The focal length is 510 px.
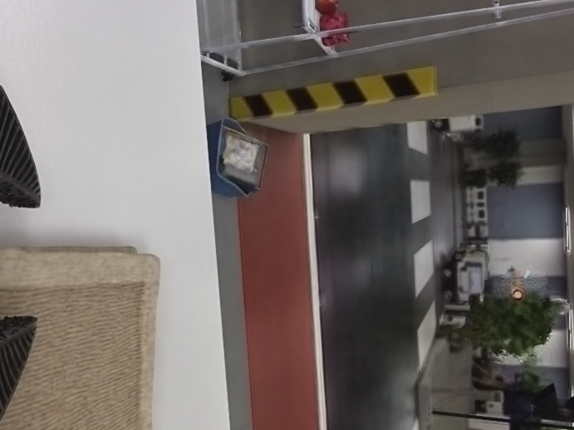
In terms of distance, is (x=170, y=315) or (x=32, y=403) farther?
(x=170, y=315)

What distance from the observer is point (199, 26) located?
5.635 ft

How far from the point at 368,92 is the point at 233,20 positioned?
1.941 ft

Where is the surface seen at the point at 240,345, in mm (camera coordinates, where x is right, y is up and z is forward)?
(-188, -529, 2053)

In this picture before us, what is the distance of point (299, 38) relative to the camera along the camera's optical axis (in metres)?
1.543

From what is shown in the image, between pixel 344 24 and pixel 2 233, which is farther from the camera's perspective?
pixel 344 24

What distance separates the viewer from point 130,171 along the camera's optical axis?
273 millimetres

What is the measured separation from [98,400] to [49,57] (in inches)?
6.16

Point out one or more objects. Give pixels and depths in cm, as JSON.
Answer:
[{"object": "blue bin", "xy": [216, 131], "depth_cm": 182.0}, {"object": "rack", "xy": [219, 43], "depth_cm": 184.2}]

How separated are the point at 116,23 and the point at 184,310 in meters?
0.168

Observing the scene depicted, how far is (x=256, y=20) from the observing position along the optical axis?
199.5cm

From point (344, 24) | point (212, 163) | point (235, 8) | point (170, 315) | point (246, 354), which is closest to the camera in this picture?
point (170, 315)

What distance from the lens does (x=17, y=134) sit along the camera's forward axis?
0.161m

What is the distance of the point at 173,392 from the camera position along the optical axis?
0.981ft

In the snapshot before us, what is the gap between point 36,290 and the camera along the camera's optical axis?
0.656ft

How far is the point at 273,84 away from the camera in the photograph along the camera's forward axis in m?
1.982

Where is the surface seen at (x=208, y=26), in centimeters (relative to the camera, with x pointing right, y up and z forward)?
(-27.1, 65.5, 177.5)

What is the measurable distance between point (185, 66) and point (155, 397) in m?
0.202
